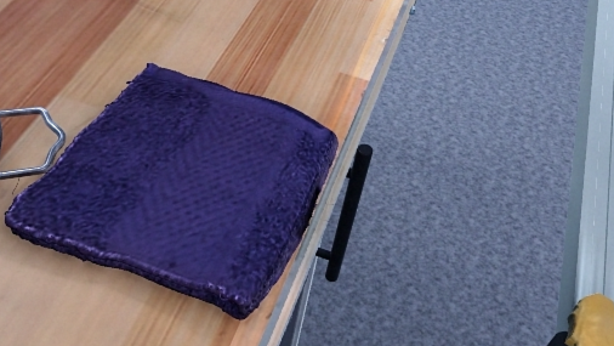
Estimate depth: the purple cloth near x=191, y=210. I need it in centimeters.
Depth: 29.8 centimetres.
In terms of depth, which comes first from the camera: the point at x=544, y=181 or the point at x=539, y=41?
Pretty sure it's the point at x=544, y=181.
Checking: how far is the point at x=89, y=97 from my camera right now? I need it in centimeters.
About 35.0 centimetres.
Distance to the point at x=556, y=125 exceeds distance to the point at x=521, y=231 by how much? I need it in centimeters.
The point at x=556, y=125 is farther by 16.8 centimetres.
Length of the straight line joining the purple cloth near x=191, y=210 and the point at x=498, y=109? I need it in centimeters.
approx 107.0 centimetres
